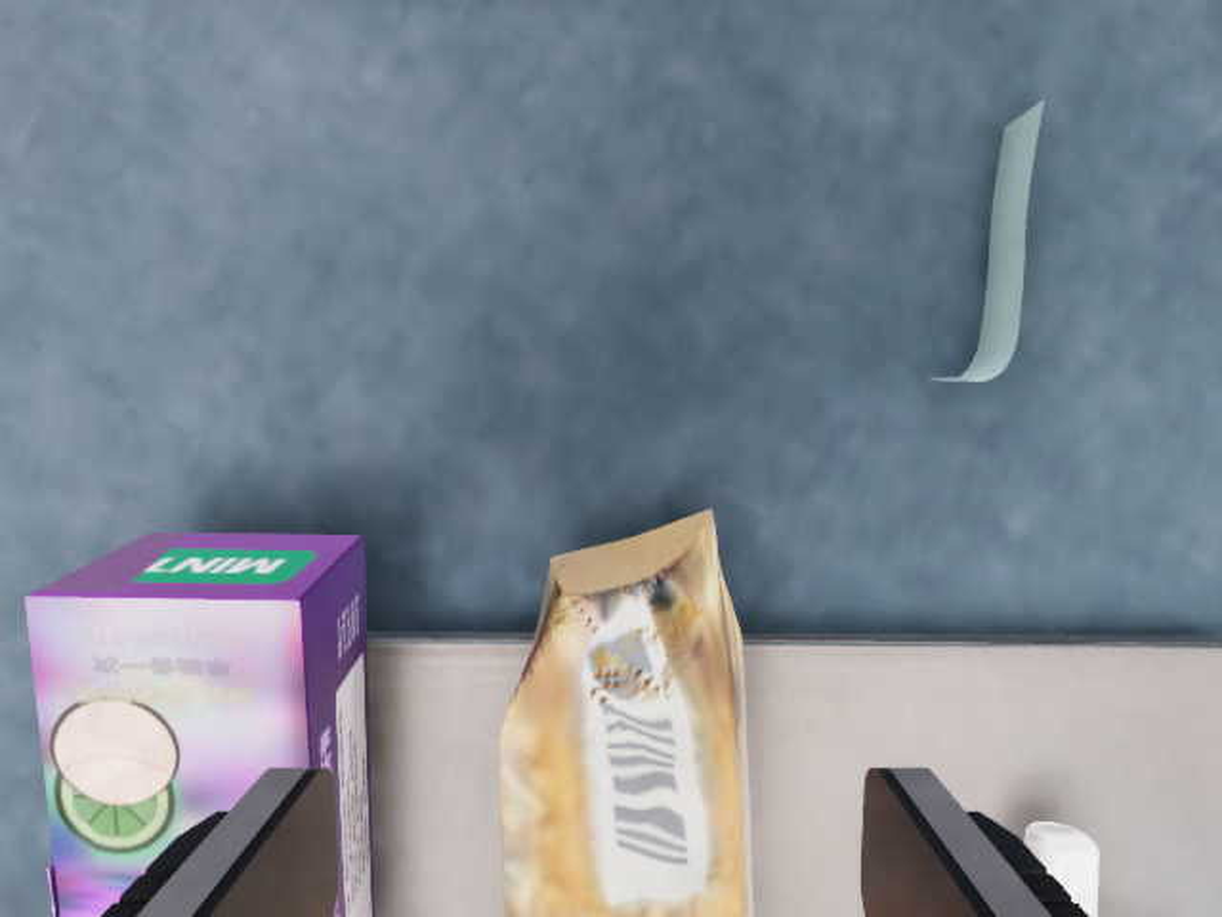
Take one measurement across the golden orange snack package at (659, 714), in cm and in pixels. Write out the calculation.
Actual span ≈ 5.1 cm
Edges: (504, 718), (744, 712)
Span in pixels = √((744 − 504)² + (718 − 712)²) = 240 px
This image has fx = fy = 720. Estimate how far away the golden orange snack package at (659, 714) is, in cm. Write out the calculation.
Distance = focal length × actual span ÷ span in pixels = 720 × 5.1 ÷ 240 = 15.3 cm
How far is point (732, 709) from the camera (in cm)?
15.3
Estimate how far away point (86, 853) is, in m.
0.148
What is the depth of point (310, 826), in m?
0.086
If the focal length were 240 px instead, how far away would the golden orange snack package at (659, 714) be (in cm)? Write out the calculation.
Distance = focal length × actual span ÷ span in pixels = 240 × 5.1 ÷ 240 = 5.1 cm
